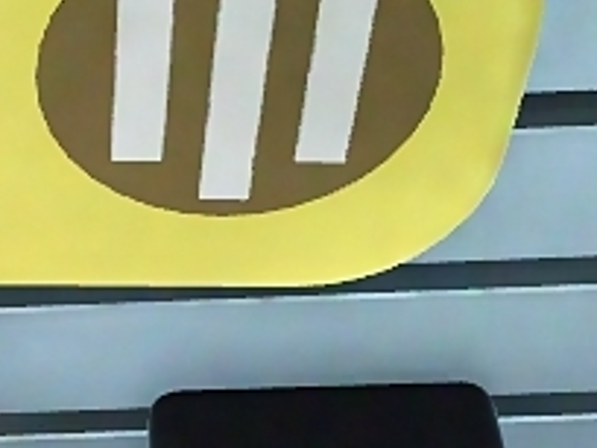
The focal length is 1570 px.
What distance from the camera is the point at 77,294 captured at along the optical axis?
212mm

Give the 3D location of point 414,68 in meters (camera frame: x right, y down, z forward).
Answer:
(0.010, -0.013, 0.138)

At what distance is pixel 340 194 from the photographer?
150 millimetres

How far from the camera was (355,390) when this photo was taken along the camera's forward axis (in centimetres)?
22.8

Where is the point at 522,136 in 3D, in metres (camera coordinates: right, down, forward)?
(0.027, -0.011, 0.195)

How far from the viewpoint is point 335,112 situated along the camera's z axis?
14.1 cm

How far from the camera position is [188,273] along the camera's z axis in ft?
0.511

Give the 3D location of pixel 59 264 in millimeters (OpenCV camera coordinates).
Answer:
(-23, 4, 153)

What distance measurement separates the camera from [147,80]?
13.5 centimetres

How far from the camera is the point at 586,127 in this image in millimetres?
196

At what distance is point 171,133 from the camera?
0.462ft

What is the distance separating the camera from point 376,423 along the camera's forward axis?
8.83 inches
